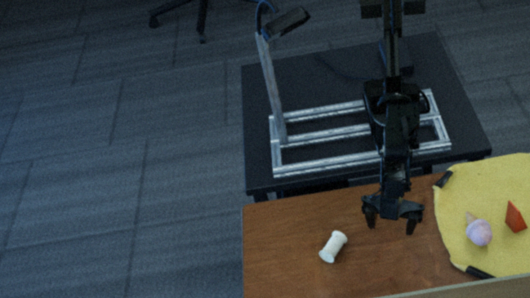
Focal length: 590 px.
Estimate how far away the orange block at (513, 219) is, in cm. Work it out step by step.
Real span ≈ 4.8 cm
Edge pixels: (507, 206), (519, 230)
Span in the image = √((519 - 507)² + (230 - 206)²) = 27 px
Depth = focal length · real span / span in the image = 590 · 4.8 / 27 = 104.9 cm
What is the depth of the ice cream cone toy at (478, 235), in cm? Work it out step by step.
Real span ≈ 4.6 cm
Edge pixels: (478, 218), (478, 245)
Span in the image = 245 - 218 = 27 px
Depth = focal length · real span / span in the image = 590 · 4.6 / 27 = 100.5 cm
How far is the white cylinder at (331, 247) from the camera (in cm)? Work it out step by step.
Real span ≈ 5.7 cm
Edge pixels: (324, 260), (342, 232)
Span in the image = √((342 - 324)² + (260 - 232)²) = 33 px
Depth = focal length · real span / span in the image = 590 · 5.7 / 33 = 101.9 cm
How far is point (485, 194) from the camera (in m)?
1.073
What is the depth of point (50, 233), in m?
2.174
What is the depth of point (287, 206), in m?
1.128
